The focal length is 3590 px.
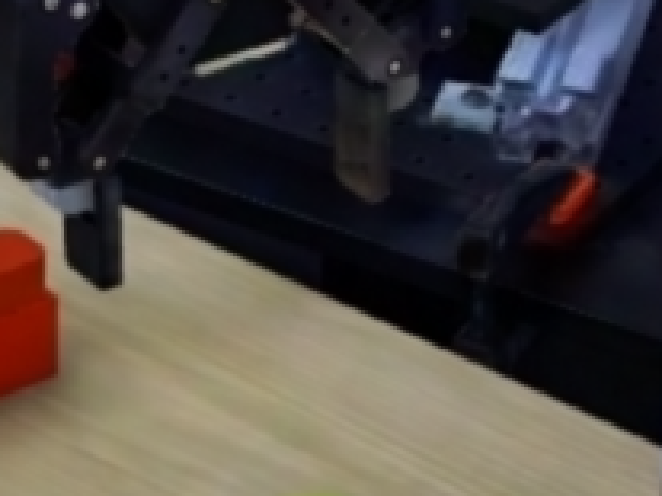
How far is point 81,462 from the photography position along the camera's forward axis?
1416 millimetres

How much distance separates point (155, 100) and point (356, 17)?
68mm

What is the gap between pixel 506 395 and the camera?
1470 mm

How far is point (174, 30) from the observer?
0.99 meters

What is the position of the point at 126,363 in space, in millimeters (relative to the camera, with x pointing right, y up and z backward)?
(-84, -47, -1479)

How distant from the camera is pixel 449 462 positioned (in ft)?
4.68

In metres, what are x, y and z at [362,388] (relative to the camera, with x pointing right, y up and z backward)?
(0.013, -0.057, -1.470)

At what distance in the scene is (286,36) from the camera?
1022 mm

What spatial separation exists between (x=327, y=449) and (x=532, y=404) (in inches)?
3.60

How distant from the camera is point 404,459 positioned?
4.682 ft

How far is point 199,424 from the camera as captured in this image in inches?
56.79

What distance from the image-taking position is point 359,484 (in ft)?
4.63

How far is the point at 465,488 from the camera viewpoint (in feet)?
4.63

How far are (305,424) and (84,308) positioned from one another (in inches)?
4.88

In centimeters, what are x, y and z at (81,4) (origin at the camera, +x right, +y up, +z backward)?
(-6.8, 6.6, -97.3)
